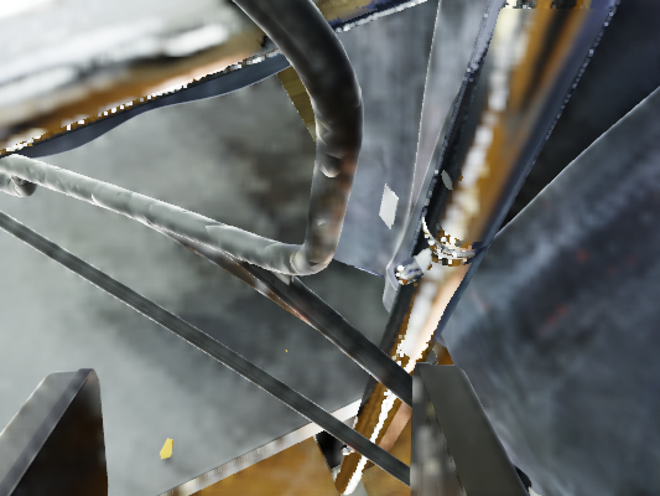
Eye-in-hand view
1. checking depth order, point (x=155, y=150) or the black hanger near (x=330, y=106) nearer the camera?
The black hanger near (x=330, y=106)
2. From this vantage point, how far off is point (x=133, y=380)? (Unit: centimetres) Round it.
Approx. 49 cm
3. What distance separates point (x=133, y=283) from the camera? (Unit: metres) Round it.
Approx. 0.52 m
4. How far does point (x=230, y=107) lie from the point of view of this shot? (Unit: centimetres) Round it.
Approx. 59 cm
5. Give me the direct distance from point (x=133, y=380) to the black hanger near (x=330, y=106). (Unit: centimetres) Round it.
Approx. 44 cm
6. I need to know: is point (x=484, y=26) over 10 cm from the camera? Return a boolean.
True
